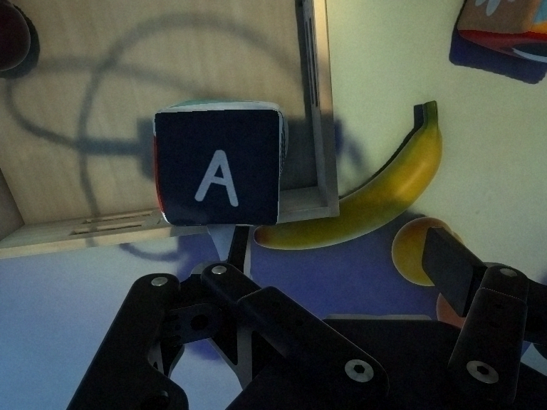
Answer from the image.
- What's the z-distance of the yellow banana @ (x=379, y=206) from the camera? A rough figure will do.
- 27 cm.
- what is distance of point (x=221, y=376) to the camera
A rough figure will do.
- 39 cm.
- Which is the far one, point (x=372, y=173) or point (x=486, y=393)?
- Point (x=372, y=173).
- how far away is point (x=476, y=127) from the camera in this shot
A rough figure will do.
- 29 cm.
- Which is the far one, point (x=205, y=98) or point (x=161, y=311)?
- Point (x=205, y=98).
- Depth of point (x=74, y=43) from the viewer? A rough figure will do.
- 25 cm.
